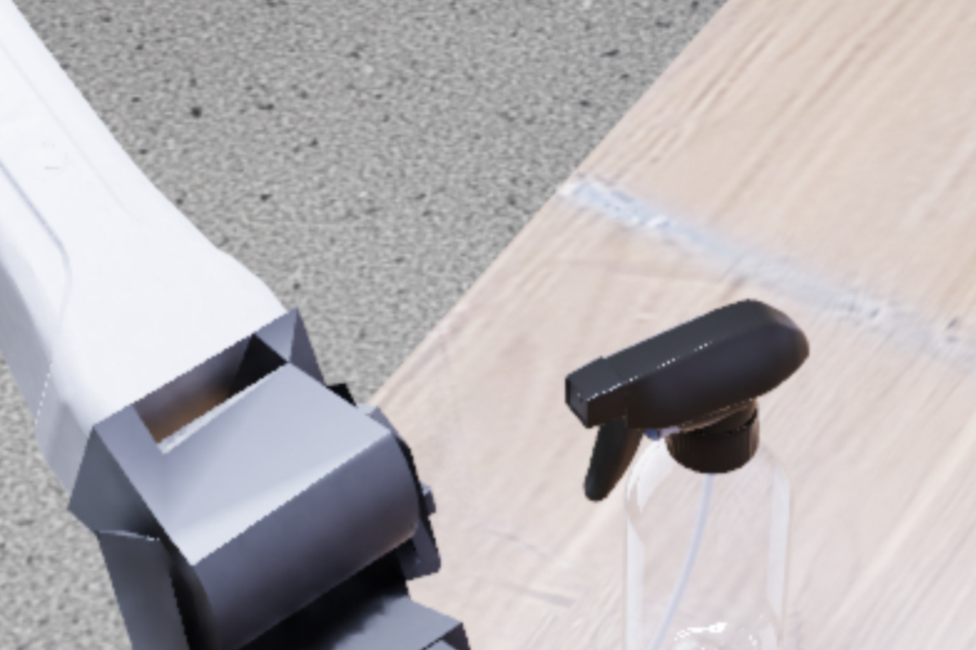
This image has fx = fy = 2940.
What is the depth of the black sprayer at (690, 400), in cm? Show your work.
Physical size: about 7.3 cm
Opposite edges: (597, 432), (801, 364)
Size in pixels = sqrt((801 - 597)^2 + (432 - 364)^2) = 215 px
Distance = focal length * physical size / size in pixels = 2940 * 7.3 / 215 = 99.8 cm
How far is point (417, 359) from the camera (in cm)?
120.4
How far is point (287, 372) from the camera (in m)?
0.787
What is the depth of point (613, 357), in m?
0.957
